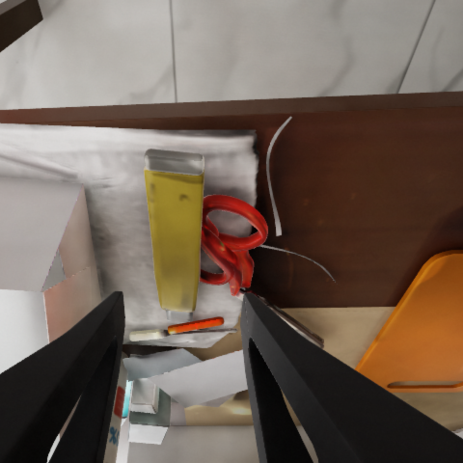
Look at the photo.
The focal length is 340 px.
[INFO] the white card at (216, 372) left/right of gripper: right
[INFO] left-right and up-down from the gripper axis to the small grey block at (137, 431): left by 0.049 m, then down by 0.268 m
[INFO] end effector to the white card at (216, 372) axial: 0.119 m
[INFO] closer to TCP (the small white block at (146, 402)/pixel (347, 306)): pixel (347, 306)
[INFO] Vertical direction from the gripper's centerline to the white card at (216, 372) in wrist view: down
[INFO] Euclidean distance to pixel (84, 204) from fingertips: 0.100 m
[INFO] pixel (285, 144) side relative to gripper (left/right): right
[INFO] the small grey block at (137, 431) forward offset from the gripper tips along the tool axis: 0.111 m
